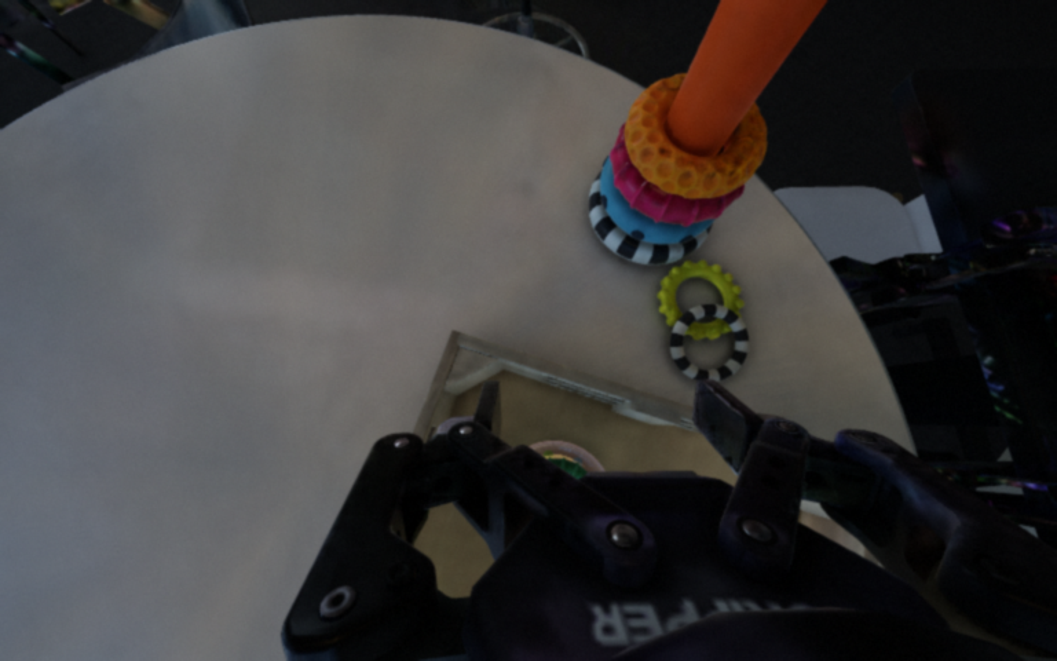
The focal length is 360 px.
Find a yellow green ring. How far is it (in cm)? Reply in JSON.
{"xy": [688, 269], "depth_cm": 29.3}
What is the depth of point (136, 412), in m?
0.272
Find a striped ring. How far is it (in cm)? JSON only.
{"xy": [739, 332], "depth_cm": 27.2}
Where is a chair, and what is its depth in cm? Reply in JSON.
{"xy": [522, 22], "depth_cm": 124.0}
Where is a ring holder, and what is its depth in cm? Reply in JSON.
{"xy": [732, 70], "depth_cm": 16.9}
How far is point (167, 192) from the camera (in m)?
0.320
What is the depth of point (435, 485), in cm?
10.6
